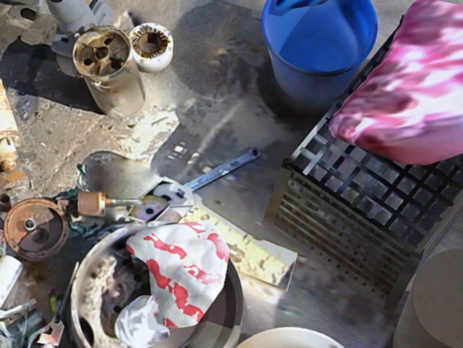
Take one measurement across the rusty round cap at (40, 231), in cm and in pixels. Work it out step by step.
True size ≈ 15.9 cm
Endpoints: (10, 209), (61, 247)
Size in the image = sqrt((61 - 10)^2 + (247 - 209)^2) = 64 px
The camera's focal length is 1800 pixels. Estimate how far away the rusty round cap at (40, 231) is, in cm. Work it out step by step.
Distance from the camera = focal length * true size / size in the image = 1800 * 15.9 / 64 = 447.2 cm
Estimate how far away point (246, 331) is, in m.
4.249
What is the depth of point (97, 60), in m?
4.317
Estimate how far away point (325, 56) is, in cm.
459.9
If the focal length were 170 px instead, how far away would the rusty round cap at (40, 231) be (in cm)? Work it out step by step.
Distance from the camera = focal length * true size / size in the image = 170 * 15.9 / 64 = 42.2 cm
